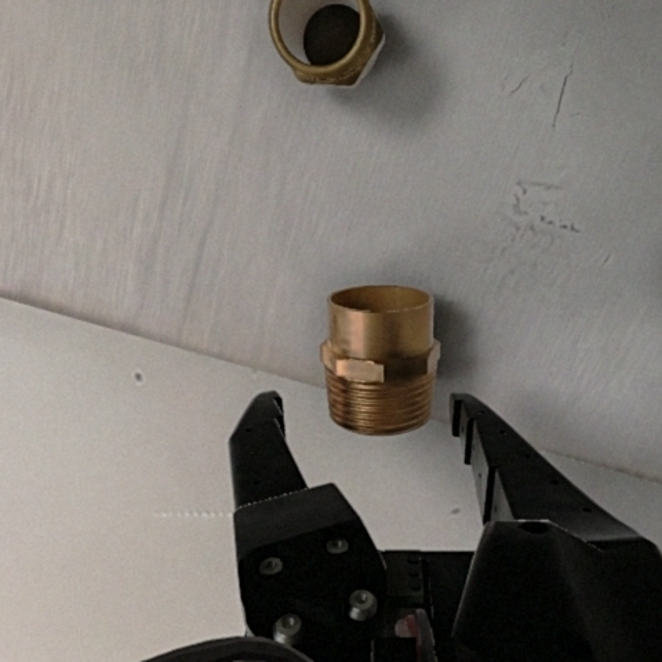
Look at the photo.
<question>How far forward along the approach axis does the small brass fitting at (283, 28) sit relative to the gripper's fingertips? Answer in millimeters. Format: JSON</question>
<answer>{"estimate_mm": 23}</answer>
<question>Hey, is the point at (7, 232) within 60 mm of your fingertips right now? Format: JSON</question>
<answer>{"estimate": false}</answer>
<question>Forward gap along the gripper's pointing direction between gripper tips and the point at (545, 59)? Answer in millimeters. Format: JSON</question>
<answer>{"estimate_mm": 45}</answer>
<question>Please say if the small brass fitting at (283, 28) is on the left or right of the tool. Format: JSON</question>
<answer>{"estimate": "left"}</answer>
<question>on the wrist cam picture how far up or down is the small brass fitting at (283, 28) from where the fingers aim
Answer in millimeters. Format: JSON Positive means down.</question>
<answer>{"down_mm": -90}</answer>
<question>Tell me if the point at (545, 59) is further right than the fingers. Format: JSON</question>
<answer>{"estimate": true}</answer>
